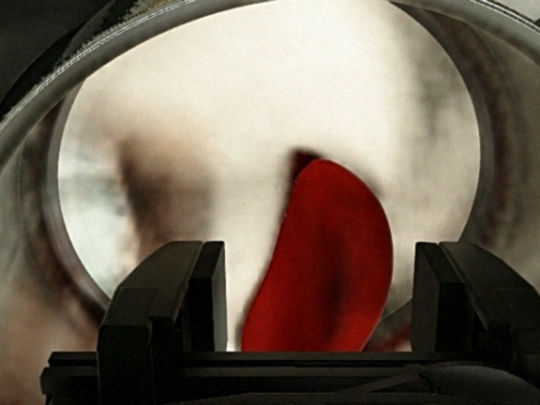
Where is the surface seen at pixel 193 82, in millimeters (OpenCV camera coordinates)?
(-17, -26, 184)

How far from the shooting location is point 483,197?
206 millimetres

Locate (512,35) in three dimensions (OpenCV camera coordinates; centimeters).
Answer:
(3.7, -2.5, 12.5)

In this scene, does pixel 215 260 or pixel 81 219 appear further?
pixel 81 219

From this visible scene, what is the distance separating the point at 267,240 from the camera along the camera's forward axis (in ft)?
0.67

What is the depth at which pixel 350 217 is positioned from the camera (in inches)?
7.38

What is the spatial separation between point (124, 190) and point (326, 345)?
0.199ft

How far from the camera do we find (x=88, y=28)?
0.16 meters

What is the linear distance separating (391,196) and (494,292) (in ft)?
0.19

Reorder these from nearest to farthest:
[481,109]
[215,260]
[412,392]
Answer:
[412,392]
[215,260]
[481,109]

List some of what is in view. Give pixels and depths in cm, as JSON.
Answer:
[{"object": "red vegetable", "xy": [331, 232], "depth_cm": 18.8}]

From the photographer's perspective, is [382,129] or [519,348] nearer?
[519,348]

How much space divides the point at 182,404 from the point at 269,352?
0.03m

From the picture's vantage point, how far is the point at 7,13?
0.642ft

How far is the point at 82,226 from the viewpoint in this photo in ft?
0.65

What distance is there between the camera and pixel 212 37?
180 millimetres

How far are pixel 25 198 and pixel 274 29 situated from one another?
66mm

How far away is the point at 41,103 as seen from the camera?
122mm
